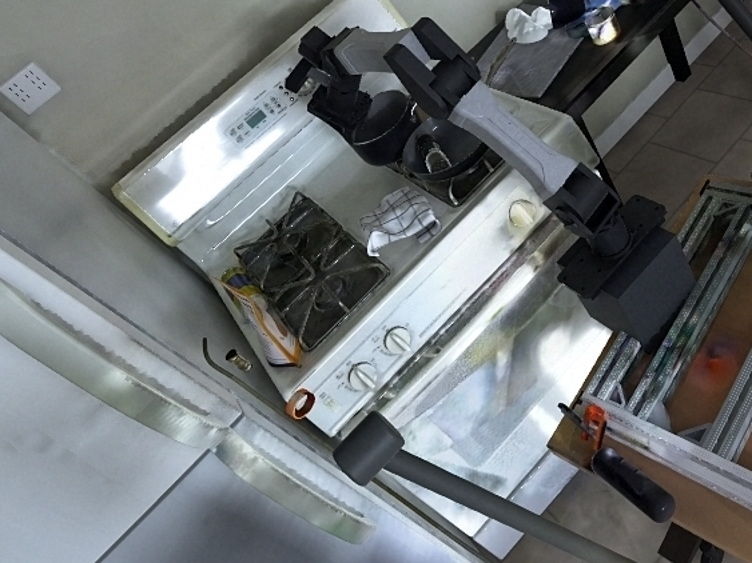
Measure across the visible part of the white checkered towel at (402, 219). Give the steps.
Real size ≈ 14.2 cm
Edges: (363, 237), (431, 207)
Apparent size = √((431 − 363)² + (237 − 207)²) = 74 px
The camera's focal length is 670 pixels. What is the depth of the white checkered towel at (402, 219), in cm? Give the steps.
Distance from the camera = focal length × real size ÷ apparent size = 670 × 14.2 ÷ 74 = 128.6 cm
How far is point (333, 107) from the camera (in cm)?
128.7
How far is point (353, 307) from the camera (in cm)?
125.4
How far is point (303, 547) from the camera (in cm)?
118.3
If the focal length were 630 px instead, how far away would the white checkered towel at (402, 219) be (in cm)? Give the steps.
Distance from the camera = focal length × real size ÷ apparent size = 630 × 14.2 ÷ 74 = 120.9 cm
